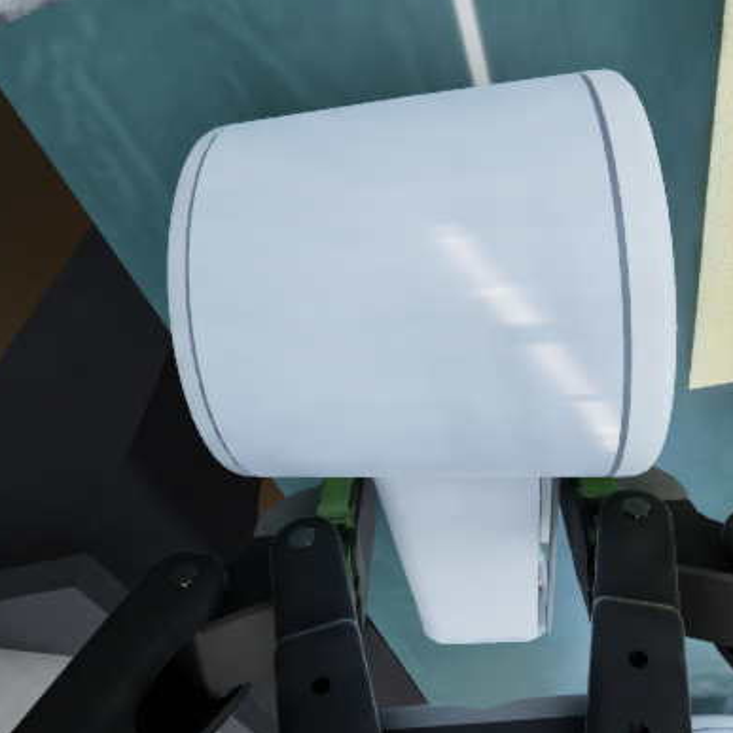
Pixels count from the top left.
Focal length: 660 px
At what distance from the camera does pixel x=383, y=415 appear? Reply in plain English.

That's 0.081 m.

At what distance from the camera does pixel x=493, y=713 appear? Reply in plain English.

That's 0.091 m.

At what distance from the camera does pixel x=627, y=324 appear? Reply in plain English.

That's 0.070 m.

